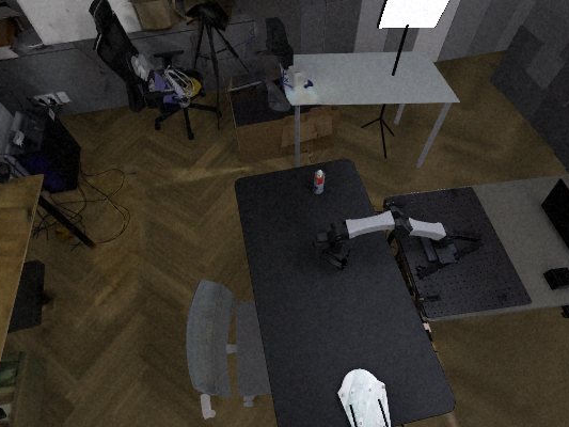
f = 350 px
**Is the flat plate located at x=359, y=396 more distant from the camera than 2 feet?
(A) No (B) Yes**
(B) Yes

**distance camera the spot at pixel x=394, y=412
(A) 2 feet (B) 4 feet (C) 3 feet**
(B) 4 feet

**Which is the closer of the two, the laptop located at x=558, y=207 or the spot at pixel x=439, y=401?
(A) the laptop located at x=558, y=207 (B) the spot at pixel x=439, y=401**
(B) the spot at pixel x=439, y=401

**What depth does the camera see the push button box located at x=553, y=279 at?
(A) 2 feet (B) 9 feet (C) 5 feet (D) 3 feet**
(C) 5 feet

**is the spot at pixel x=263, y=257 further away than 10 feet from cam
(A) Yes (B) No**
(B) No

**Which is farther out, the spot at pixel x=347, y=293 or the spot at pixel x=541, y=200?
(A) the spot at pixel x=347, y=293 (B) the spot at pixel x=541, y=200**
(B) the spot at pixel x=541, y=200

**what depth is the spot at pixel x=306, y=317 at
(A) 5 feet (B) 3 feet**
(A) 5 feet

